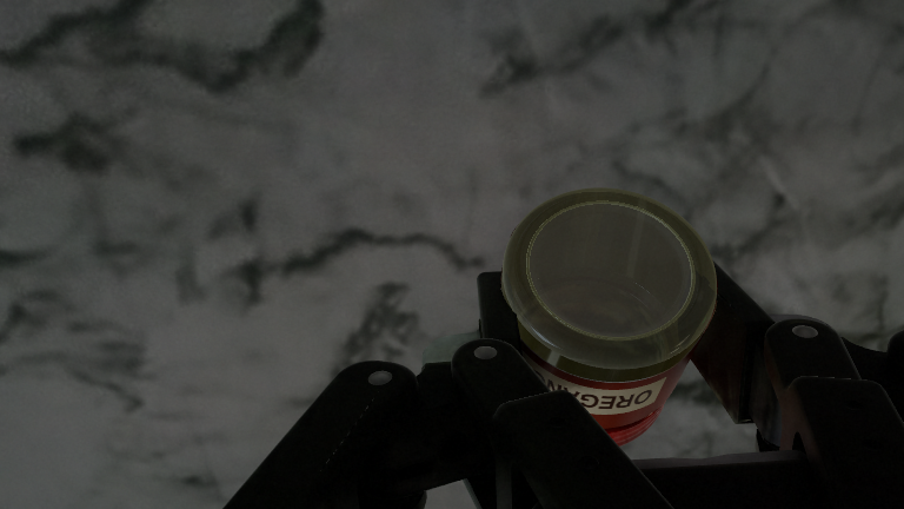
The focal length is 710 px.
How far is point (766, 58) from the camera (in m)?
0.21
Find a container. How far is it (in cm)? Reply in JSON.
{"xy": [584, 289], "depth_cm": 14.7}
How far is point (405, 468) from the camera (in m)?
0.12
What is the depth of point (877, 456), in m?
0.09
